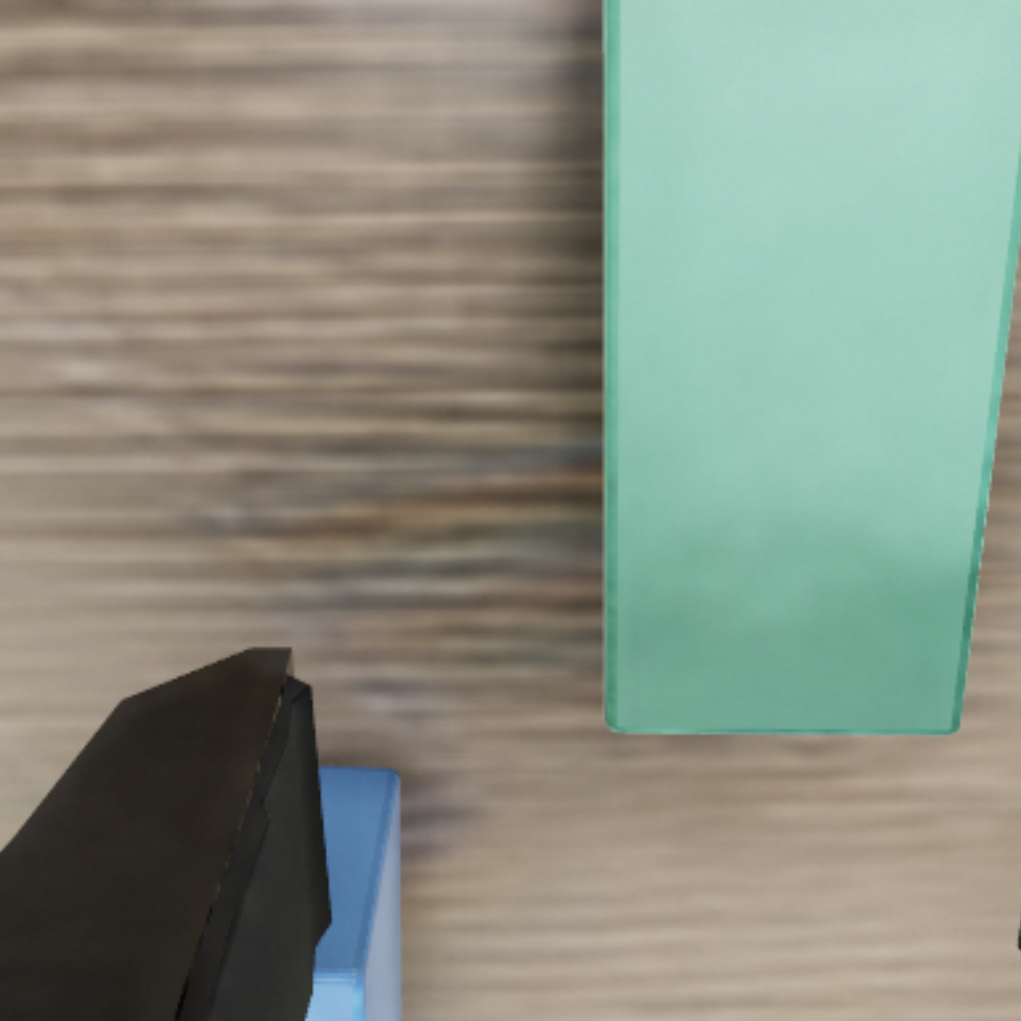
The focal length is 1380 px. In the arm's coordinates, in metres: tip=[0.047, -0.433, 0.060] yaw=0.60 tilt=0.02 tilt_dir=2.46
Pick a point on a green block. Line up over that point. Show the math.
Green block: at (860, 173)
Spot straight below the gripper: (664, 694)
Offset right in the picture ≈ 0.013 m
Offset up in the picture ≈ 0.042 m
Picture right, in the arm's axes = (cos(yaw), sin(yaw)) = (cos(0.60), sin(0.60)) = (0.825, 0.565)
Picture up, in the arm's axes = (-sin(yaw), cos(yaw)) = (-0.565, 0.825)
Move = offset right × picture right + offset up × picture up = 0.013 × (0.825, 0.565) + 0.042 × (-0.565, 0.825) = (-0.013, 0.042) m
Goal = tip + move = (0.047, -0.433) + (-0.013, 0.042) = (0.034, -0.391) m
Distance to move = √((-0.013)² + 0.042²) = 0.044 m
Lined up before the move (within 0.02 m)? 0.044 ≥ 0.02, so no
